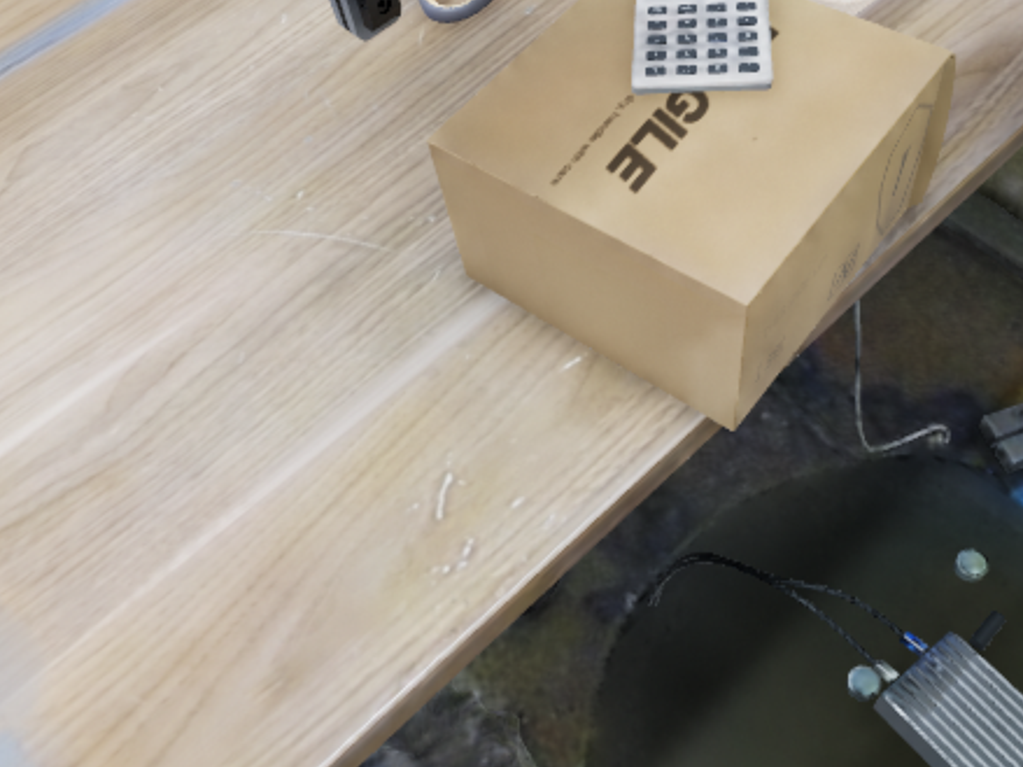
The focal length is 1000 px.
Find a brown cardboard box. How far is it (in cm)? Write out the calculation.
Position in the image: (555, 143)
Opposite edges: (520, 53), (869, 257)
Apparent span = sqrt((869 - 520)**2 + (257 - 53)**2) = 404 px
Actual span ~ 17.2 cm
Distance = focal length * actual span / apparent span = 1000 * 17.2 / 404 = 42.6 cm
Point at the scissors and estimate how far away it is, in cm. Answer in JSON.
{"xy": [434, 8], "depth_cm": 56.6}
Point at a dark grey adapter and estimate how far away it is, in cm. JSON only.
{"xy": [1017, 451], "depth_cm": 130.4}
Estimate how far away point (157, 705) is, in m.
0.382
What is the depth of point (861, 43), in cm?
40.0
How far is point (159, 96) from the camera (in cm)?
56.4
